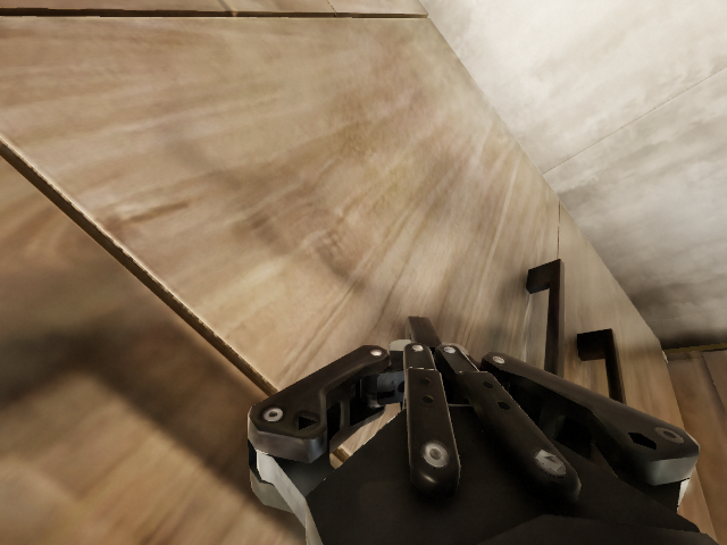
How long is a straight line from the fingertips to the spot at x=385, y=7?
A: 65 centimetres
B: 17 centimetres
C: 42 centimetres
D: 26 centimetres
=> C: 42 centimetres
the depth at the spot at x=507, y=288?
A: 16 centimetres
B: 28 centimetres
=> B: 28 centimetres
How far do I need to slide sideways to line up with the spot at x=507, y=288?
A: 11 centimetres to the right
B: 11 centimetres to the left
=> A: 11 centimetres to the right
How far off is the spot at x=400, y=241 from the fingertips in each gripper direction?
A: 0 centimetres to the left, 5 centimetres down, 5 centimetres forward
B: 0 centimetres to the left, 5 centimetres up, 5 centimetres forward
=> B: 0 centimetres to the left, 5 centimetres up, 5 centimetres forward
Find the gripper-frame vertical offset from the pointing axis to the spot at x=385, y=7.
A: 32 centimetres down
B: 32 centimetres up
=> B: 32 centimetres up
